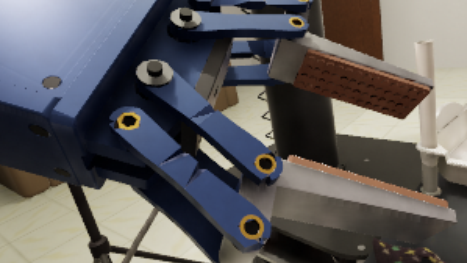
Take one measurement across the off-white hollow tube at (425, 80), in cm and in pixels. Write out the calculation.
True size: about 18.0 cm
Edges: (424, 40), (428, 148)
Size in the image = sqrt((428 - 424)^2 + (148 - 40)^2) = 108 px
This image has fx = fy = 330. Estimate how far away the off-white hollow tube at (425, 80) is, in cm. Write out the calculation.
Distance from the camera = focal length * true size / size in the image = 330 * 18.0 / 108 = 55.0 cm
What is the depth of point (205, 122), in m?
0.095
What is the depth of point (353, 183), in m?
0.100
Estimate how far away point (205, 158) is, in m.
0.119
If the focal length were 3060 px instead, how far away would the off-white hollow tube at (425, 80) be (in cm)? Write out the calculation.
Distance from the camera = focal length * true size / size in the image = 3060 * 18.0 / 108 = 510.0 cm
